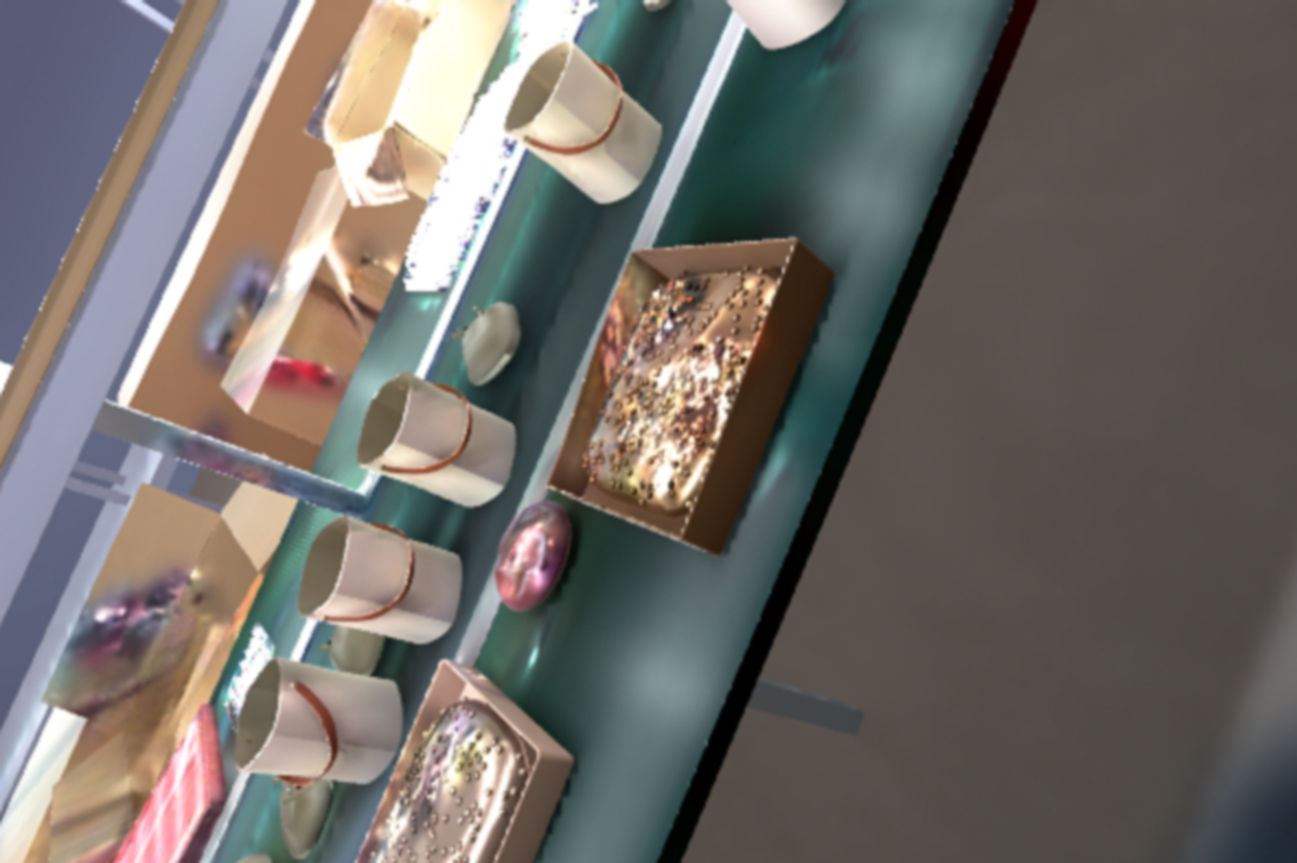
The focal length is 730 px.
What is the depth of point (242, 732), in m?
0.789
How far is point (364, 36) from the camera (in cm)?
156.2
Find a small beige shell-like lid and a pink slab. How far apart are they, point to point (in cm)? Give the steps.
Small beige shell-like lid: pixel (491, 349), depth ≈ 92.1 cm
Pink slab: pixel (171, 802), depth ≈ 120.4 cm
Gap in the image plane ≈ 89.8 cm
Depth gap = 120.4 - 92.1 = 28.3 cm
Total distance = √(gap in the image plane² + depth gap²) = √(89.8² + 28.3²) = 94.2 cm
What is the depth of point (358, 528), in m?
0.759
